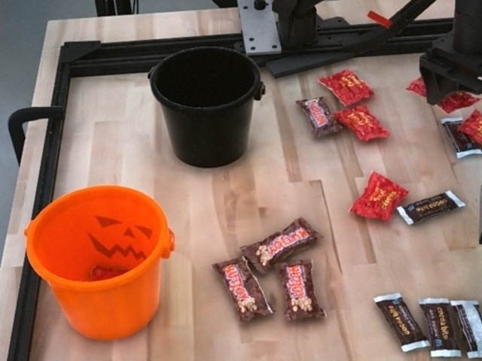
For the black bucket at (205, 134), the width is 14 centimeters.
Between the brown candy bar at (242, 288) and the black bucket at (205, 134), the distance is 23 centimeters.
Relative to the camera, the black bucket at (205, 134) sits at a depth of 106 centimeters.
